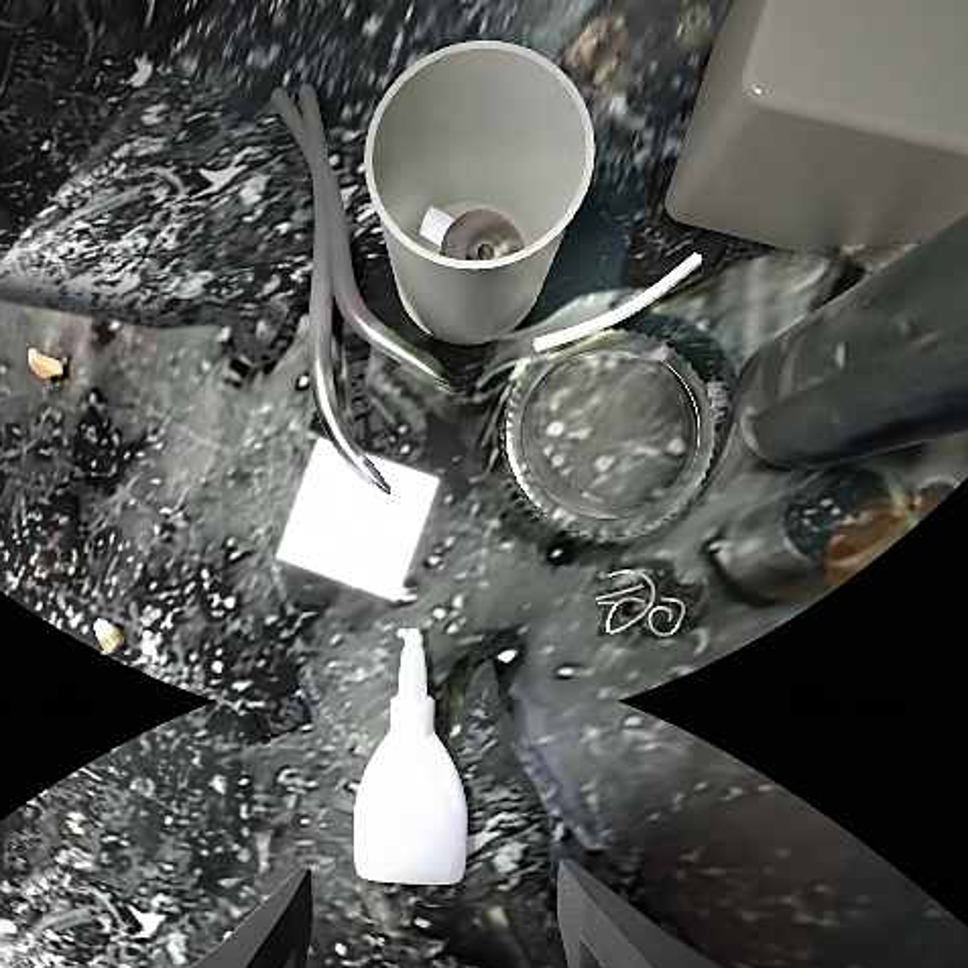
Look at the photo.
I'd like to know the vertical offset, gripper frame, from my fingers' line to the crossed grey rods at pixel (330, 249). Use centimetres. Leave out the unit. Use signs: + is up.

17.5

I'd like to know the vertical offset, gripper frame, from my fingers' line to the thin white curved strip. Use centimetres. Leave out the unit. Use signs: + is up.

15.2

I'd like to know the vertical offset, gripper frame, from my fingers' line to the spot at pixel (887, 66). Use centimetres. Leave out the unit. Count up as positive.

19.8

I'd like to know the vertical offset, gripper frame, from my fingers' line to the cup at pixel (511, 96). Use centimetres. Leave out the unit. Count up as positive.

19.9

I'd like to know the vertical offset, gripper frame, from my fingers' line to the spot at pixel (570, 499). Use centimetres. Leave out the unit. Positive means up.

8.5

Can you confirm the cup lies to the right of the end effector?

Yes.

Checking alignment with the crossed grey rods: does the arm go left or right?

left

